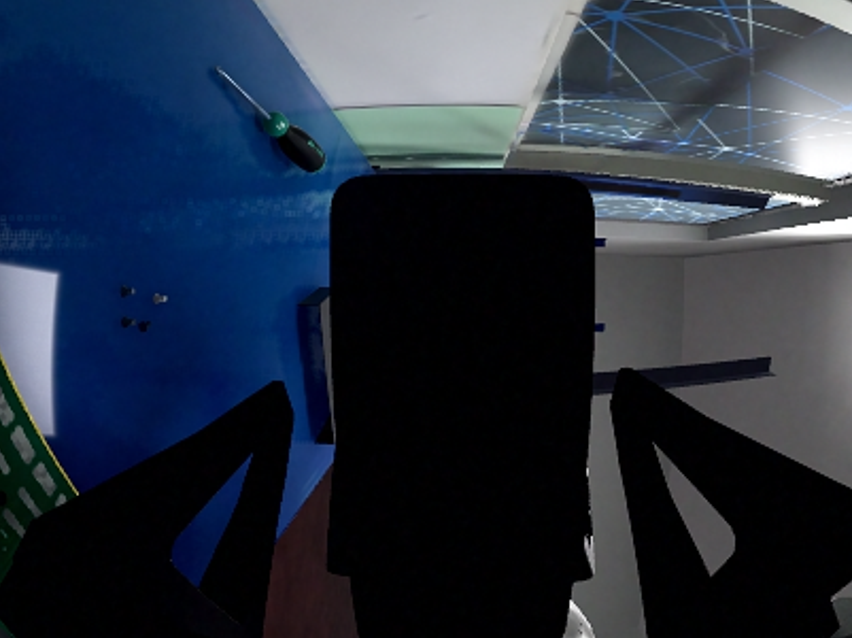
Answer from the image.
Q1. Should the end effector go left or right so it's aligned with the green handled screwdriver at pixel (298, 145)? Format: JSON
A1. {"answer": "left"}

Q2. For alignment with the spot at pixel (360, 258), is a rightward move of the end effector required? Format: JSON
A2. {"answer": false}

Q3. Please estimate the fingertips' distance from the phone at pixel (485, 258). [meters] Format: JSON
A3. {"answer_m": 0.039}

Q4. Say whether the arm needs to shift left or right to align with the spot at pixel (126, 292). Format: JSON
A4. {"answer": "left"}

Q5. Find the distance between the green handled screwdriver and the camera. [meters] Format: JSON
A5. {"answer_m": 0.316}

